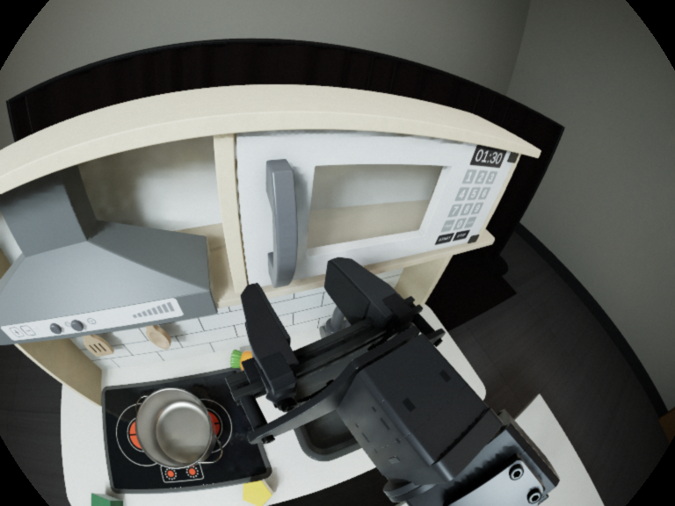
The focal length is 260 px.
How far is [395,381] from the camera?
67 mm

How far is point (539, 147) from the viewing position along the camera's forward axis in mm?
1092

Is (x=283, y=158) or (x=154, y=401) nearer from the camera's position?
(x=283, y=158)

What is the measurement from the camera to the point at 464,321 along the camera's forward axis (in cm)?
122.7

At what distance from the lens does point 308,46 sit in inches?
28.44

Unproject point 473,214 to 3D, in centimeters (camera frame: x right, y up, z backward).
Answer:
(14.8, 4.2, -26.1)

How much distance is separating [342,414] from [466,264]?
1.696m

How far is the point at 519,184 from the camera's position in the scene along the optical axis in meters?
1.260

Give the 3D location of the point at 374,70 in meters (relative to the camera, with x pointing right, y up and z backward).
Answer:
(0.151, 0.739, -0.888)

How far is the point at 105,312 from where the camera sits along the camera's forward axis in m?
0.138

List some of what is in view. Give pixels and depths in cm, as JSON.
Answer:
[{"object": "yellow block", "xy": [254, 488], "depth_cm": 23.1}, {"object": "pot", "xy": [179, 441], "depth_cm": 27.5}, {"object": "wooden slotted spatula", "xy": [102, 349], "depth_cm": 25.9}, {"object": "wooden spoon", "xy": [157, 334], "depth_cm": 28.7}]

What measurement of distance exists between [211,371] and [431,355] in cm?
42.4

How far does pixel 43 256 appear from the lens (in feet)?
0.377

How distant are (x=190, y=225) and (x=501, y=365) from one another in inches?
54.27

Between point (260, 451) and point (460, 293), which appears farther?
point (460, 293)

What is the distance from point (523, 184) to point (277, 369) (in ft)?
5.492

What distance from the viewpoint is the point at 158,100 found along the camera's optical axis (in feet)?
0.459

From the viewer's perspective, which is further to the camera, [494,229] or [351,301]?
[494,229]
